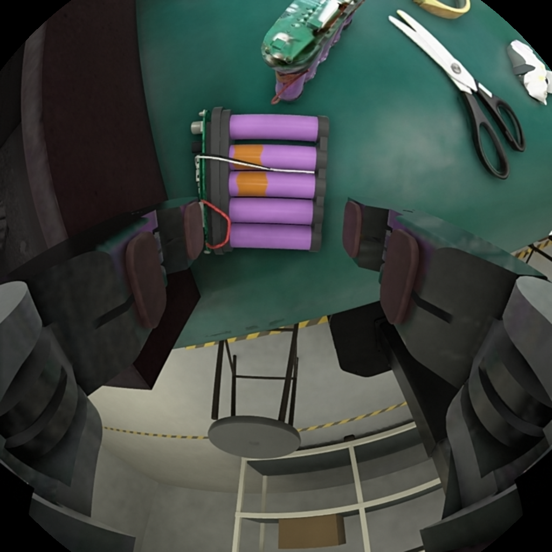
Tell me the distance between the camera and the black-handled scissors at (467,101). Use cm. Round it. 12
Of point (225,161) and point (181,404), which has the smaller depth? point (225,161)
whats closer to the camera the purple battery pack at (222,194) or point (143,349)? point (143,349)
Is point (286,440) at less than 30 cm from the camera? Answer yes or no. no
